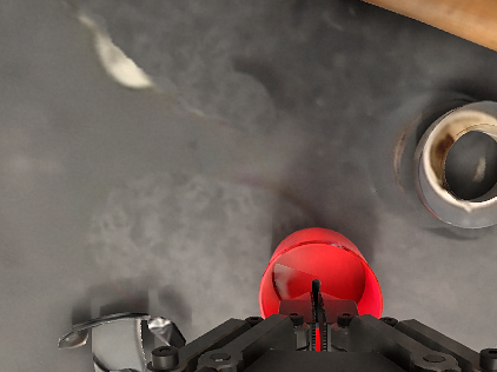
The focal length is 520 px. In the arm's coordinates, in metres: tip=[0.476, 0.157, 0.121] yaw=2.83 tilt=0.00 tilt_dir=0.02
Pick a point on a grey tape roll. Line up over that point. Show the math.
Grey tape roll: at (425, 174)
Where the gripper would land: (313, 275)
Offset right in the picture: about 0.054 m
Offset up in the picture: about 0.053 m
Picture right, in the arm's axes = (cos(yaw), sin(yaw)) = (cos(2.83), sin(2.83)) = (-0.952, 0.307)
Picture up, in the arm's axes = (-sin(yaw), cos(yaw)) = (-0.307, -0.952)
Move = offset right * picture right + offset up * picture up = 0.054 * (-0.952, 0.307) + 0.053 * (-0.307, -0.952) = (-0.068, -0.034) m
New position = tip + move = (0.476, 0.157) + (-0.068, -0.034) = (0.408, 0.123) m
Length of the move = sqrt((-0.068)^2 + (-0.034)^2) = 0.076 m
Already lined up (within 0.02 m)? 0.076 >= 0.02, so no
